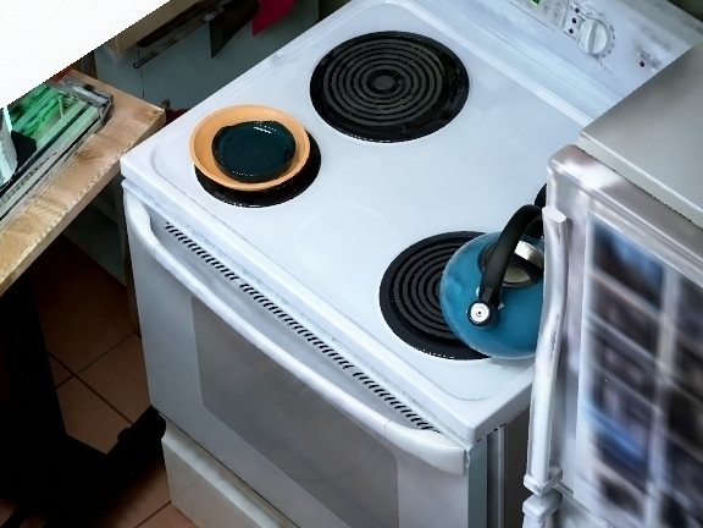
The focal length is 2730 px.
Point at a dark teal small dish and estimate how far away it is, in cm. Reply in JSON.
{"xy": [238, 142], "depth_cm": 413.8}
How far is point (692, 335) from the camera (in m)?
2.999
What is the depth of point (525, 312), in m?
3.760
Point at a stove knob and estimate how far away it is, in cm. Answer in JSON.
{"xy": [593, 36], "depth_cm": 399.9}
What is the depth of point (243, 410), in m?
4.314
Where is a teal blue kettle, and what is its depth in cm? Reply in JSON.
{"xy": [469, 301], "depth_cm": 378.1}
